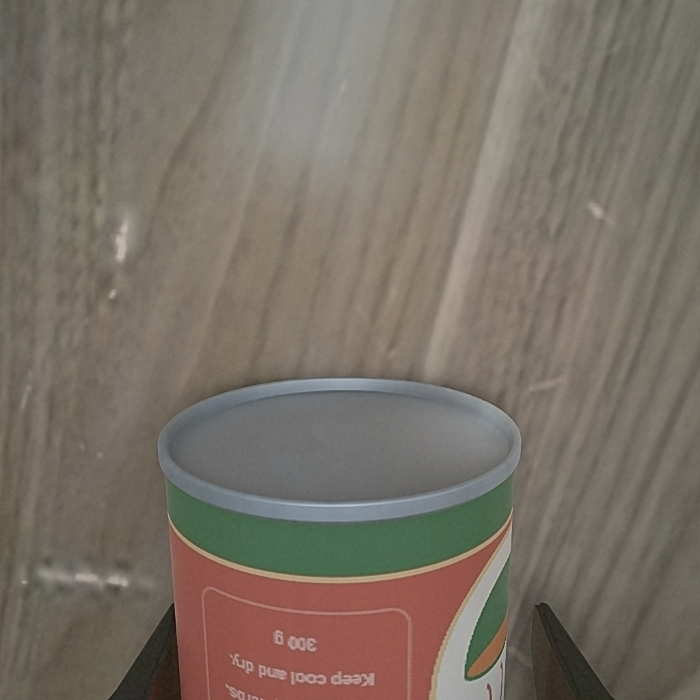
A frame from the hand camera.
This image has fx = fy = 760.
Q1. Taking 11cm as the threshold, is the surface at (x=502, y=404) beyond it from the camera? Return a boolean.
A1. True

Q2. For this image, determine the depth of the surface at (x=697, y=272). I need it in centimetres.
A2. 16.8cm.

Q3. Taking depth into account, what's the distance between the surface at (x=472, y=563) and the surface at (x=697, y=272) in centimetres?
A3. 8.9cm.

